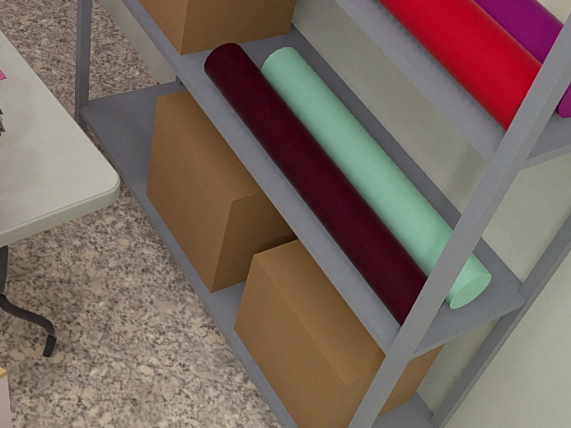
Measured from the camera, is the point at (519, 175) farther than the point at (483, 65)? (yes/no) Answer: Yes
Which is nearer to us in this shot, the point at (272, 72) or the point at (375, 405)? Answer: The point at (375, 405)
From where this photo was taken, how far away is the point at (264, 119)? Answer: Roughly 1.74 m
